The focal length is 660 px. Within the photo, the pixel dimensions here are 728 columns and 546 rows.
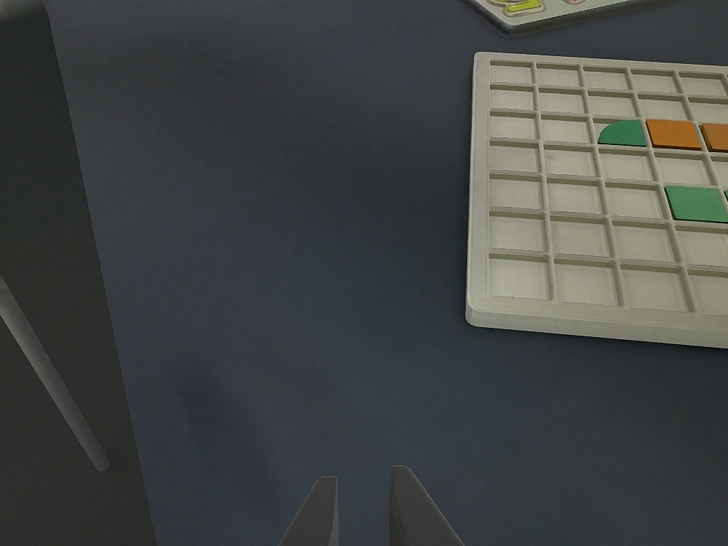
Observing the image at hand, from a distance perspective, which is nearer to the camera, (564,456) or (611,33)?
(564,456)

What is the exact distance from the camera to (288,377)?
0.260 metres

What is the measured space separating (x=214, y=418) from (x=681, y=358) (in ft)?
0.612

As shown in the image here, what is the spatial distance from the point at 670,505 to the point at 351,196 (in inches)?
7.79

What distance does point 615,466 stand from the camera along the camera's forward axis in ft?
0.765

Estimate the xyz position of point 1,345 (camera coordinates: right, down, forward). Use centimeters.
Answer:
(-65.9, 13.1, 119.6)

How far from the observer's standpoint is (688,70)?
40.4 centimetres

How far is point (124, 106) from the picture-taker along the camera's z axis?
39.7cm

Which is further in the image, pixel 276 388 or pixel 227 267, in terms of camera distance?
pixel 227 267

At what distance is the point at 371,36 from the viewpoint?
0.458 metres

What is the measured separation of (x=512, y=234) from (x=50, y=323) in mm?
1139

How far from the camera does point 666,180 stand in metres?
0.334

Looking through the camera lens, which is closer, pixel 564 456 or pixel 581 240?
pixel 564 456

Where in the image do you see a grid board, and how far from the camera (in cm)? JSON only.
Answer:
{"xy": [577, 252], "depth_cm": 29.8}

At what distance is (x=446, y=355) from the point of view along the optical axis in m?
0.267

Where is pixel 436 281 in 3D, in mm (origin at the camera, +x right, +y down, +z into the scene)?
(32, 4, 296)

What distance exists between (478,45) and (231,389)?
0.307 metres

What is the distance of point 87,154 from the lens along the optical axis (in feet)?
1.192
